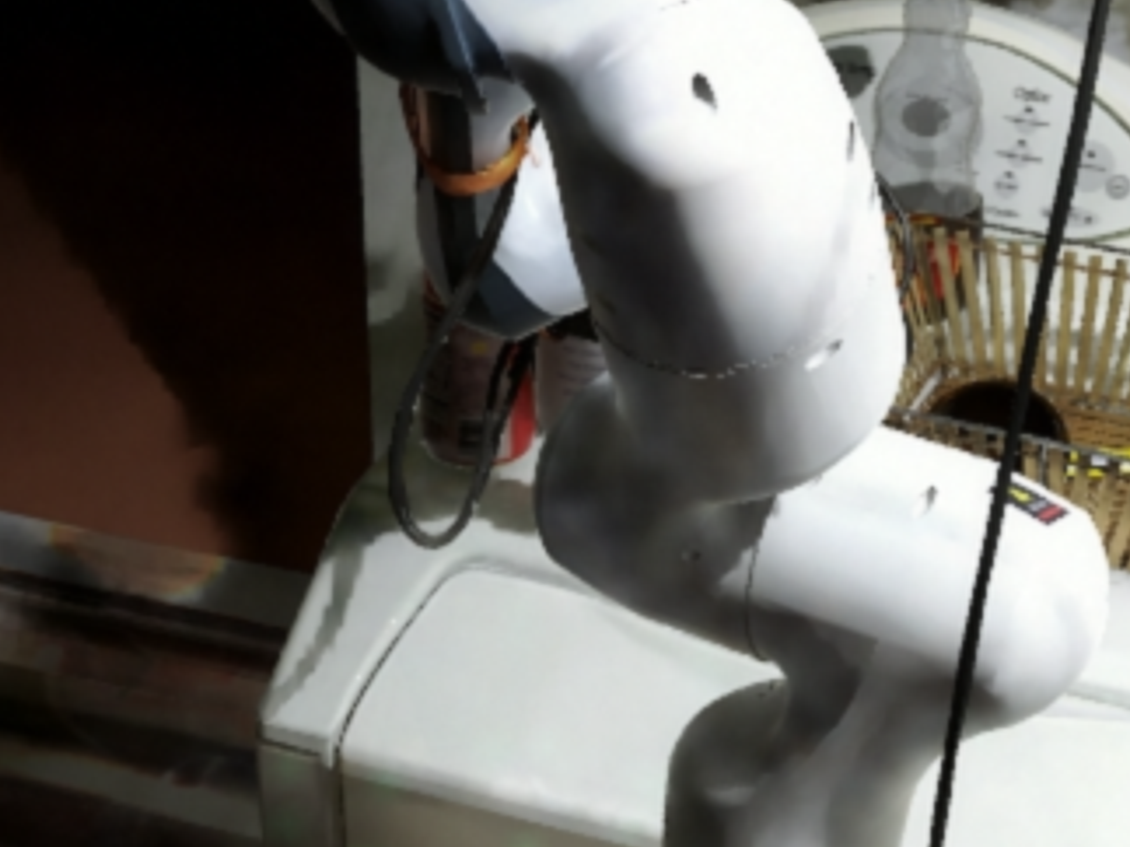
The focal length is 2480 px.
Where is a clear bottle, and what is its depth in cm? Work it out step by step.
Position in the image: (942, 120)
Edges: (874, 98), (983, 98)
Span in pixels = 983 - 874 = 109 px
Physical span ≈ 6.9 cm
Depth = focal length × physical span / span in pixels = 2480 × 6.9 / 109 = 157.0 cm
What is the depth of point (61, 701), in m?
2.67
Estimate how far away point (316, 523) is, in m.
2.86
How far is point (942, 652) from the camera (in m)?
0.98
